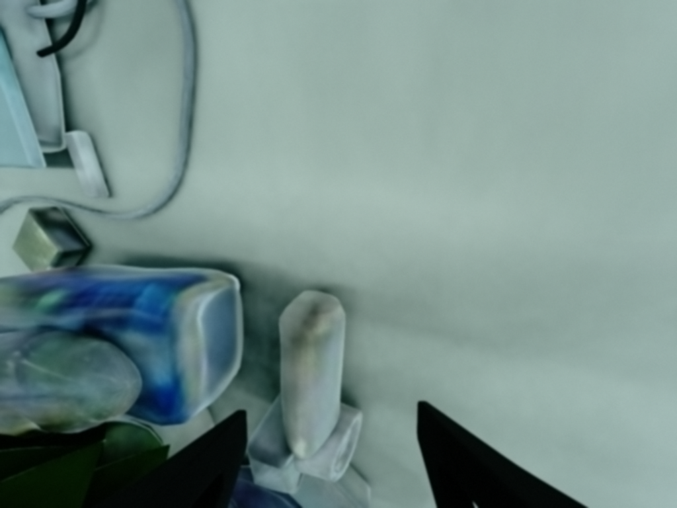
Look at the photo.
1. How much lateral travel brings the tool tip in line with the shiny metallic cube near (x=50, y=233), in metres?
left 0.238 metres
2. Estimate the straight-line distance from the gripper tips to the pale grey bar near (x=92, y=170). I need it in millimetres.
approx. 235 millimetres
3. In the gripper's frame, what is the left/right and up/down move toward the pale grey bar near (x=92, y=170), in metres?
left 0.184 metres, up 0.117 metres
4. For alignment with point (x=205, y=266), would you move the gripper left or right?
left
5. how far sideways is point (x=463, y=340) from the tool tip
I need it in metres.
right 0.078 metres
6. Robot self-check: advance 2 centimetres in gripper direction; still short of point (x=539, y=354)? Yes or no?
yes
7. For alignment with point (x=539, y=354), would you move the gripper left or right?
right
